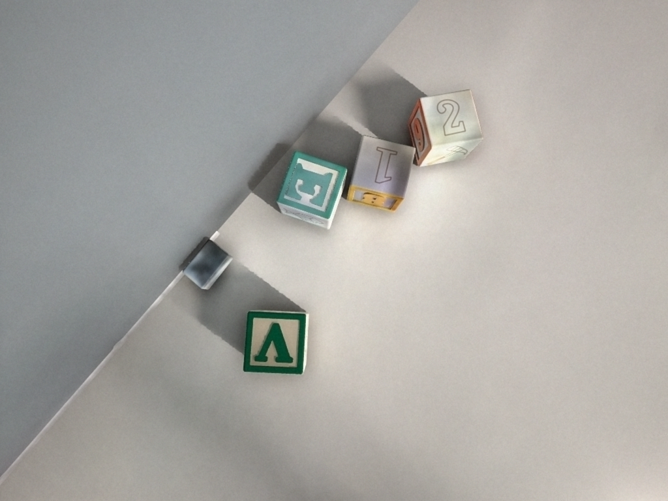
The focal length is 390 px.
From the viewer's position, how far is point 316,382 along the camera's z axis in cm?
22.2

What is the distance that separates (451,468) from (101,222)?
213mm

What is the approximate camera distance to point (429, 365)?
0.225m

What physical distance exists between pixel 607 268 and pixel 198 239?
241 millimetres

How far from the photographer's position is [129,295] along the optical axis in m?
0.191

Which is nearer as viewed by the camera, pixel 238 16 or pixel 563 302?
pixel 238 16

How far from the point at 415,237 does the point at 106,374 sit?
195mm

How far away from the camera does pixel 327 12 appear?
165 mm

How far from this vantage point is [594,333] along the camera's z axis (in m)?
0.230

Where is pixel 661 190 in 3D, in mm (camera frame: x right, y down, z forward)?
(204, -38, 243)

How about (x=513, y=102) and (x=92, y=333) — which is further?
(x=513, y=102)

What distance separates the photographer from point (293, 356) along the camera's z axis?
19.5 centimetres

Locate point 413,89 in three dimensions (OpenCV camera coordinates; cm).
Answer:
(5.1, -10.2, 24.8)

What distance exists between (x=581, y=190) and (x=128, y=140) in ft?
0.814

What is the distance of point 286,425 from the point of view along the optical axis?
21.9 cm

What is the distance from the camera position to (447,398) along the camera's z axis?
223 mm

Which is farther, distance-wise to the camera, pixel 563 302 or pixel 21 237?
pixel 563 302
